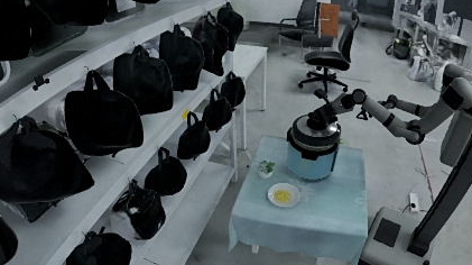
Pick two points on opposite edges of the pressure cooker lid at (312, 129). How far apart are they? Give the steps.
Physical span: about 23.4 cm
Edge pixels: (291, 129), (340, 129)
Apparent span = 340 - 291 = 49 px
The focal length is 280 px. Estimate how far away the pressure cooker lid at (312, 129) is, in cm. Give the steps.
Distance from the camera = focal length * physical span / apparent span = 280 * 23.4 / 49 = 133.7 cm
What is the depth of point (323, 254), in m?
1.178
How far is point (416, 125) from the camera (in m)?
0.937
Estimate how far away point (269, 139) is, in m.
1.639
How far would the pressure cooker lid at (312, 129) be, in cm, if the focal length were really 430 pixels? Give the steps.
Distance from the camera = focal length * physical span / apparent span = 430 * 23.4 / 49 = 205.3 cm
